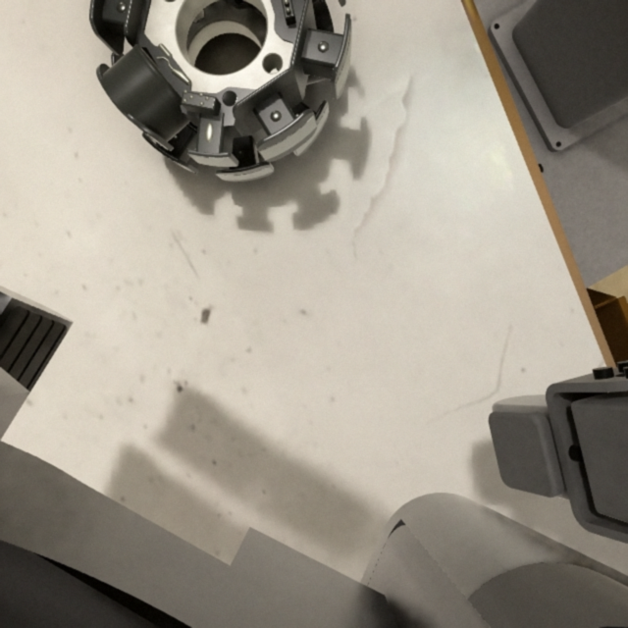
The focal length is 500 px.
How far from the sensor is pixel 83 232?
0.706 ft

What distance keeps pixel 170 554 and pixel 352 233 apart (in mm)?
203

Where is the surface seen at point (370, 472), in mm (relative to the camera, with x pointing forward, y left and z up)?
(226, -25, -72)

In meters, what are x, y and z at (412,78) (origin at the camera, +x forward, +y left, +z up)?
(0.209, -0.041, 0.098)

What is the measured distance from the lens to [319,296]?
0.218 meters

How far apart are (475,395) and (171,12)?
0.620 ft

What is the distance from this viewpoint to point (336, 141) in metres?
0.212

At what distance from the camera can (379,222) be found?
21.5cm

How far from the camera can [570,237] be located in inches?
24.98

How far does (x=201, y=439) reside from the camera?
0.224m

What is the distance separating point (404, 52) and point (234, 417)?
0.565ft

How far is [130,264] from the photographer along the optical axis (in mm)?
217

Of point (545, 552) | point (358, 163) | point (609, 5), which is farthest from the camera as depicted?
point (609, 5)

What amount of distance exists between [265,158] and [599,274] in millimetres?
603

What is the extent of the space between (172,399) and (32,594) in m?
0.212

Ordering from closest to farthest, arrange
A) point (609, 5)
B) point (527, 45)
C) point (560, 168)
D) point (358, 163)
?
point (358, 163) → point (609, 5) → point (527, 45) → point (560, 168)

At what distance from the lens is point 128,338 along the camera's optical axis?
0.220 m

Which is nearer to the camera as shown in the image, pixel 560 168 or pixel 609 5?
pixel 609 5

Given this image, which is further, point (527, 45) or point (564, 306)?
point (527, 45)

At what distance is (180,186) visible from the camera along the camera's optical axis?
214mm

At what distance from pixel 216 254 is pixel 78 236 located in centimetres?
6.0

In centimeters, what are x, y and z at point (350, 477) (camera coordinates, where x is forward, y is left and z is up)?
(22.6, -1.7, -7.4)

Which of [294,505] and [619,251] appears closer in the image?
[294,505]
